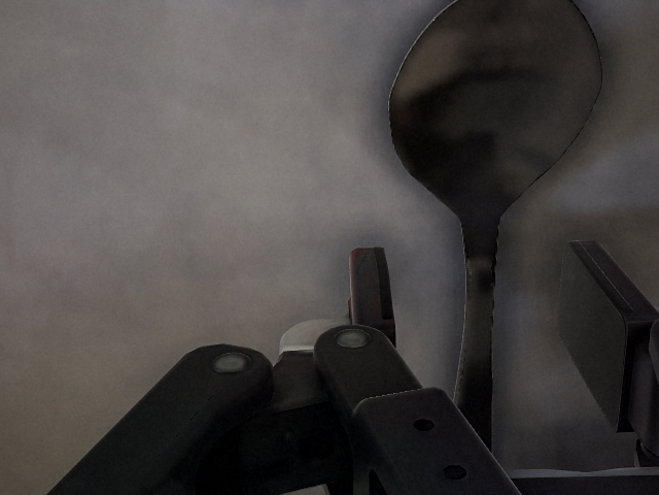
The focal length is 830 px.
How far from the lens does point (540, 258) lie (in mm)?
182

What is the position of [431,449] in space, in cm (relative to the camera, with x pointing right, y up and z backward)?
(1.1, -2.3, -9.4)

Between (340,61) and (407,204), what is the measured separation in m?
0.035

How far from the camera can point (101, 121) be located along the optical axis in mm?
162

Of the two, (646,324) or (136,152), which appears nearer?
(646,324)

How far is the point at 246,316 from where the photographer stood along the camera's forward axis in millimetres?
190

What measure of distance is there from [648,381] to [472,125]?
0.058 metres

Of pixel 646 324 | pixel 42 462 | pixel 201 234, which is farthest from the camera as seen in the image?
pixel 42 462

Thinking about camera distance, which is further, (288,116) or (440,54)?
(288,116)

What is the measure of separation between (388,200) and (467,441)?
0.279ft

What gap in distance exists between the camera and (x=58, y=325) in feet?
0.628

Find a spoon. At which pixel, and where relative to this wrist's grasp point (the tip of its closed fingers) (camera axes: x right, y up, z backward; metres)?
[465,124], offset (-0.003, 0.033, 0.014)

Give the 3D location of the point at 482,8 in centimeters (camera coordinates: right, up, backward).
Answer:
(2.4, 3.8, -13.2)

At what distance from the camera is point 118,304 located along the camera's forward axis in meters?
0.188

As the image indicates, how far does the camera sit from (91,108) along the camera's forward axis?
16.1 cm

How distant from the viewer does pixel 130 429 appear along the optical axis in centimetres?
10.5

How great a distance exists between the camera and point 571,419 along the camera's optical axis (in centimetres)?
21.0

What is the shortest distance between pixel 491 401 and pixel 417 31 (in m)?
0.092
